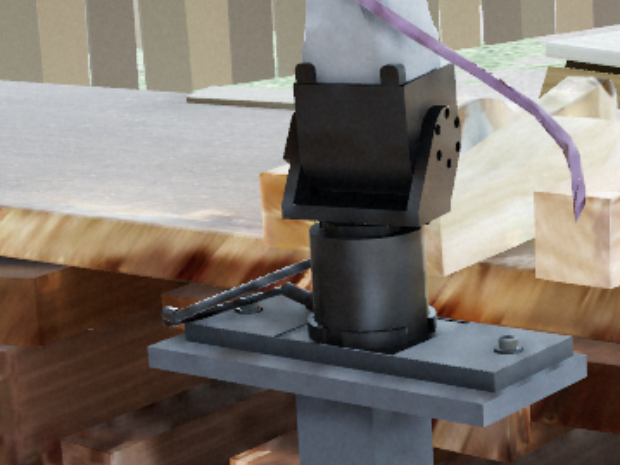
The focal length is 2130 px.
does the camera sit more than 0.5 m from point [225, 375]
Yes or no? Yes
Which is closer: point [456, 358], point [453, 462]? In this photo, of point [456, 358] and point [453, 462], the one closer to the camera is point [456, 358].
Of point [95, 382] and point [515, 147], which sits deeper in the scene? Between point [515, 147] and point [95, 382], the one that lies farther from the camera is point [95, 382].
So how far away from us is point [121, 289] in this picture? Point [121, 289] is at a depth of 1.7 m.
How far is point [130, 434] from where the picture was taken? Along the camera's viewing axis, point [130, 434] is 1.7 m out.
